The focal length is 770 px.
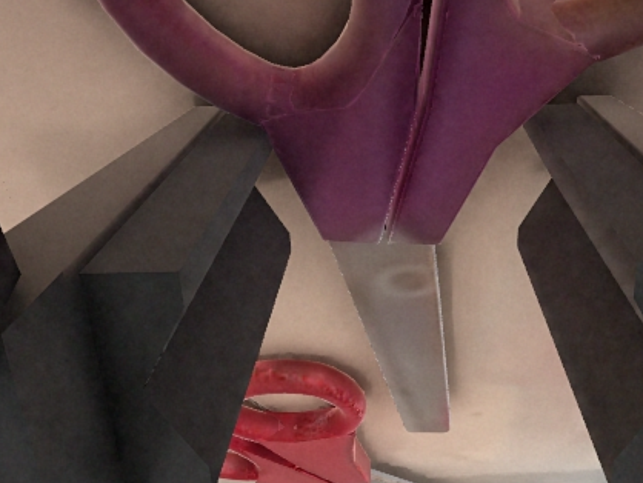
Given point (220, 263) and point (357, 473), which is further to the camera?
point (357, 473)

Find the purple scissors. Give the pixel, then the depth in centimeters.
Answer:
[331, 125], 9.7 centimeters

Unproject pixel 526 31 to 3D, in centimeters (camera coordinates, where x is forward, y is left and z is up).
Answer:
(8.4, -2.2, 2.3)

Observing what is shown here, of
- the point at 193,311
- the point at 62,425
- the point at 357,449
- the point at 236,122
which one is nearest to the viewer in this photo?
the point at 62,425

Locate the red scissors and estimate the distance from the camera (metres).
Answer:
(283, 442), 0.201 metres

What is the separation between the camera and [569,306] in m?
0.083

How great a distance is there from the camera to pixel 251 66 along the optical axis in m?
0.095

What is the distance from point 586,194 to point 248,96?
44 mm

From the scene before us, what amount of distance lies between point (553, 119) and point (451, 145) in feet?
0.043

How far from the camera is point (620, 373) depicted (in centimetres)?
6.7

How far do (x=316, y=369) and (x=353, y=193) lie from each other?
7.7cm

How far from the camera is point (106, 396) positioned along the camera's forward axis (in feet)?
0.207

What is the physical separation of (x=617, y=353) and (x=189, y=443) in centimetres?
3.9

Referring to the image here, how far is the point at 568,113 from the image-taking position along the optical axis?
0.328 ft

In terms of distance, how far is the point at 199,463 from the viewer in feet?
0.213

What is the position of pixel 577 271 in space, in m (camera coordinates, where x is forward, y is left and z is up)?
(0.086, -0.029, -0.003)

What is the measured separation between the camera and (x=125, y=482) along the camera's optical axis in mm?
66

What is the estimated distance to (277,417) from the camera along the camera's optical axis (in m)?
0.205
